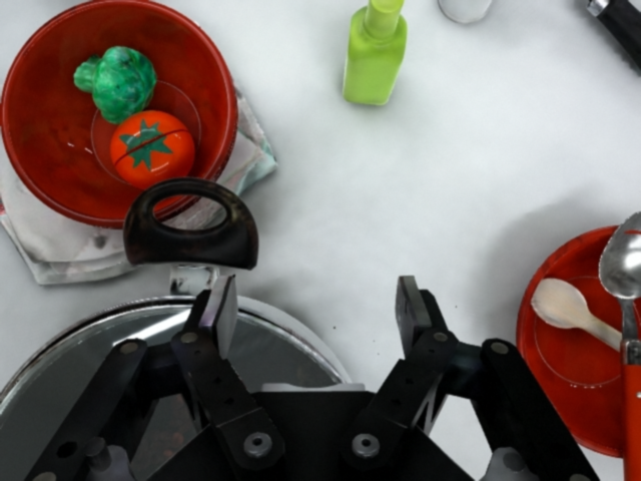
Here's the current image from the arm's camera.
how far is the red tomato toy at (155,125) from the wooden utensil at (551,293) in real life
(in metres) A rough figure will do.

0.32 m

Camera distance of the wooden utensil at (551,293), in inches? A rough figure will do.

14 in

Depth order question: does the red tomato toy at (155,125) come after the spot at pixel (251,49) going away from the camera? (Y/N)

N

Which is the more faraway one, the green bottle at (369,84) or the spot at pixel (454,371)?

the green bottle at (369,84)

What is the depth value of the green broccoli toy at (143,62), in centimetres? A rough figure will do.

33 cm

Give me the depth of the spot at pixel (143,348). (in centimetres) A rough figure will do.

15 cm

